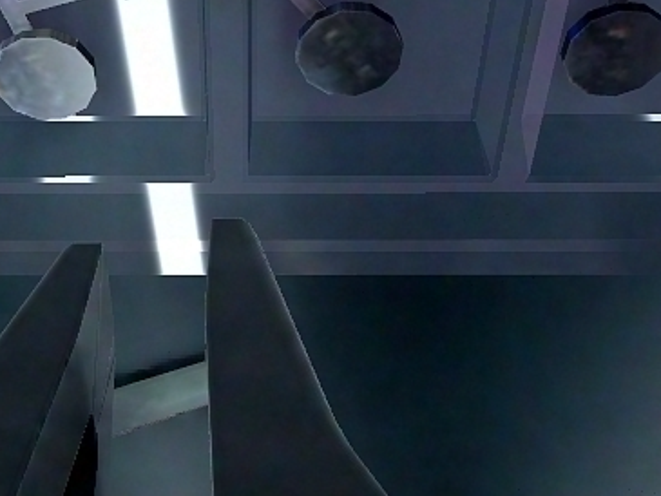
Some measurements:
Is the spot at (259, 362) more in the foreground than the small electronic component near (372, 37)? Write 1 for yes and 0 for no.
1

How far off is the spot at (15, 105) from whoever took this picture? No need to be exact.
14 centimeters

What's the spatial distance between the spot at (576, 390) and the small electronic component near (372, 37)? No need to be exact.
9 centimeters

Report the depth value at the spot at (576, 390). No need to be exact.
20 centimeters

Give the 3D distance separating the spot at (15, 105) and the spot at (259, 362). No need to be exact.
8 centimeters

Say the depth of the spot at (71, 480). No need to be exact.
9 centimeters

